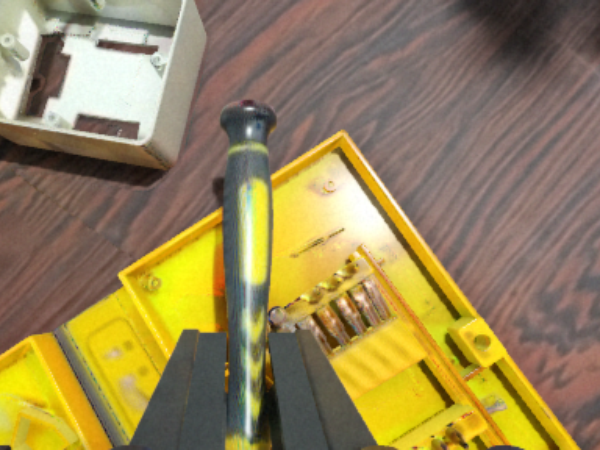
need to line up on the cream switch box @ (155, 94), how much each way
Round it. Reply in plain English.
For the TCP to aim directly at the cream switch box, the required in-plane correction is 0.04 meters left and 0.08 meters up.
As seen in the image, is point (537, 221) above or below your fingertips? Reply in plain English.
Point (537, 221) appears above the fingertips in the image.
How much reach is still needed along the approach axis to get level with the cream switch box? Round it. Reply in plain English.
In the pointing direction, the distance still to close between the jaws and the cream switch box is 0.09 meters.
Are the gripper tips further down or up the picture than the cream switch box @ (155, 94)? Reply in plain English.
In the picture, the gripper tips appear further down.
